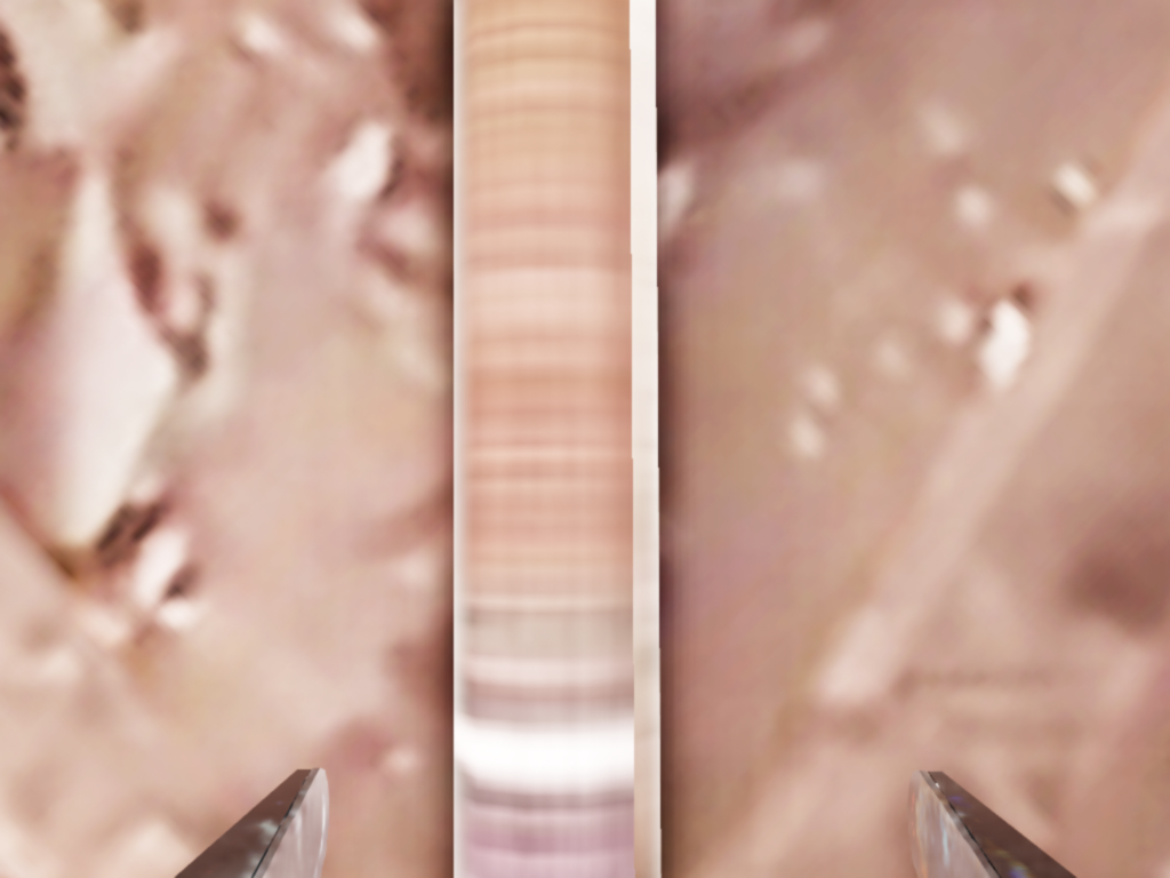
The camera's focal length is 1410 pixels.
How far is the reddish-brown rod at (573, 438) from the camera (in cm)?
14.4
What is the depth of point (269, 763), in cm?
16.0
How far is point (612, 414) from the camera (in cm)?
14.1
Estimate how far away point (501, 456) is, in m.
0.141
